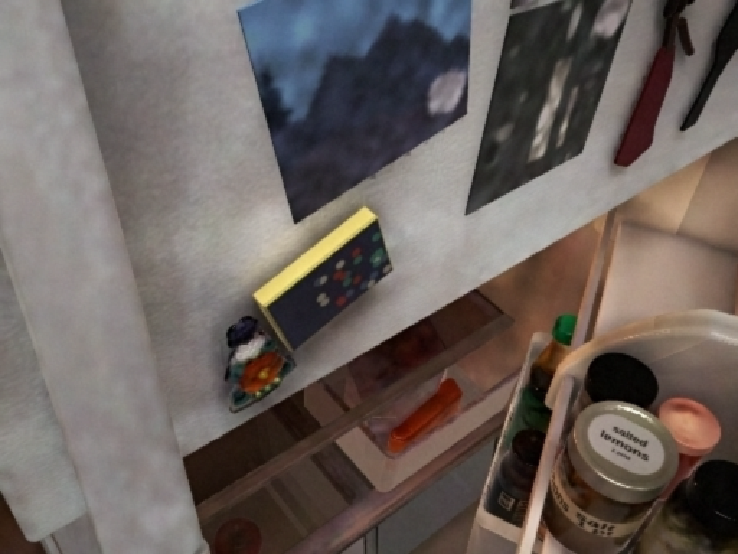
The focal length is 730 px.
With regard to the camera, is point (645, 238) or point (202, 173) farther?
point (645, 238)

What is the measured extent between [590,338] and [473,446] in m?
0.276

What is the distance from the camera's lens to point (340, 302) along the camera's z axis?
292mm

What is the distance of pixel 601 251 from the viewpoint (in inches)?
26.99

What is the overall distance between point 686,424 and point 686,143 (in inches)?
7.48

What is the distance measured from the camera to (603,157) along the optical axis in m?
0.400

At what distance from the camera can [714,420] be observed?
0.507 m

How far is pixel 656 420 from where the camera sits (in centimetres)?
47.8

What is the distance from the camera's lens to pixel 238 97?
0.212m

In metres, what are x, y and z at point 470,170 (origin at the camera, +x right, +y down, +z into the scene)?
(0.044, -0.046, 0.319)

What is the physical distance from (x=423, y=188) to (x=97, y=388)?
16.1 centimetres

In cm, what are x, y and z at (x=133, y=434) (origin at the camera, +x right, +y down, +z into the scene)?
(-6.7, 4.5, 20.8)

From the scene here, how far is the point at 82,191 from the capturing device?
15.3 centimetres

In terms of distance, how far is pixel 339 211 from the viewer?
27.5cm

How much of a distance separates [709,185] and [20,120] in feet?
2.356

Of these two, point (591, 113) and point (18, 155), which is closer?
point (18, 155)

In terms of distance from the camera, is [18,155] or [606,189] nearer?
[18,155]

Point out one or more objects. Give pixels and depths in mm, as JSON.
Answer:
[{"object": "dark blue magnet", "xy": [297, 306], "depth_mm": 275}]
